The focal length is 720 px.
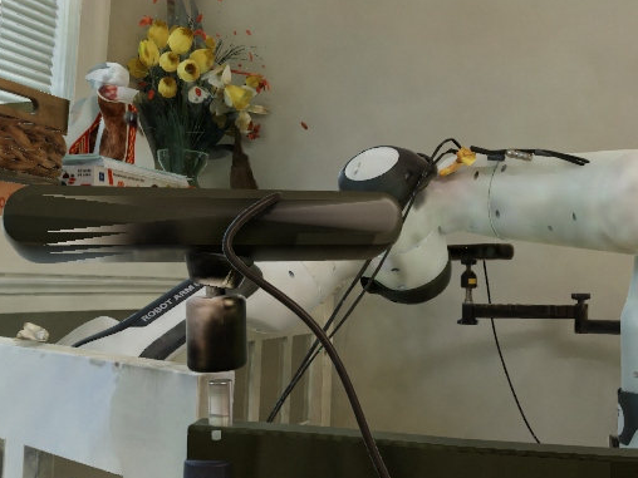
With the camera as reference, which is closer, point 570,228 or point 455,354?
point 570,228

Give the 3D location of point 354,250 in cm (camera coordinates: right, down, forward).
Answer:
(1.8, 0.6, 34.3)

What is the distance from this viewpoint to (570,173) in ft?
2.489

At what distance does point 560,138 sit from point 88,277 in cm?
96.1

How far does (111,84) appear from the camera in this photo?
1257 millimetres

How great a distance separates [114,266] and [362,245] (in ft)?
2.252

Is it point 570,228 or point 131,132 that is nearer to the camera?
point 570,228

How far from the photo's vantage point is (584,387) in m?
1.382

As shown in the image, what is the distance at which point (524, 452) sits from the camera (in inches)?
11.94

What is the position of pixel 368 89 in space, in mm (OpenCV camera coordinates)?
(116, -339, 1630)

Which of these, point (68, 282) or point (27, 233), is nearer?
point (27, 233)

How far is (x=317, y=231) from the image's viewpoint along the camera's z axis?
0.333 meters

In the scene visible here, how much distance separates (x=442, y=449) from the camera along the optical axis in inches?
12.16

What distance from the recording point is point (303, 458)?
1.048ft

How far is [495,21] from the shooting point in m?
1.509

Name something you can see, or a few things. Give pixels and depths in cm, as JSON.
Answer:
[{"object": "flower vase", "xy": [177, 122], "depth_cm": 162.8}]

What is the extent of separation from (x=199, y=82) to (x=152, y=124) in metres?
0.164

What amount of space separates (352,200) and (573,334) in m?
1.186
